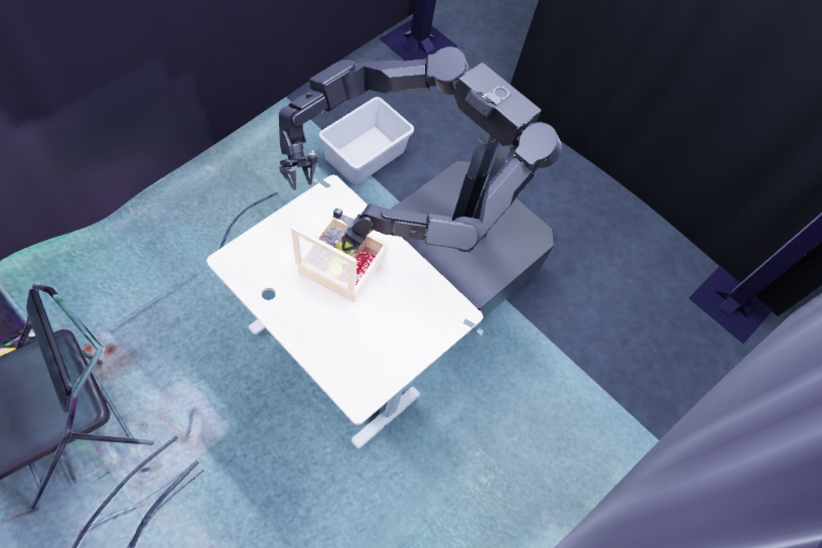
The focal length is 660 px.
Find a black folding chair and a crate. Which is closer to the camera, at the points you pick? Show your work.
Black folding chair: pixel (42, 379), depth ~ 228.5 cm
Crate: pixel (355, 132), depth ~ 336.4 cm
Compare the depths: 228.5 < 336.4
Closer: black folding chair
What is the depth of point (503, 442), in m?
2.769
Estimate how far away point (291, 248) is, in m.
2.362
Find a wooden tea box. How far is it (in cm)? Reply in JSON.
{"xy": [339, 270], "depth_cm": 212.2}
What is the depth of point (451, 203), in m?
2.973
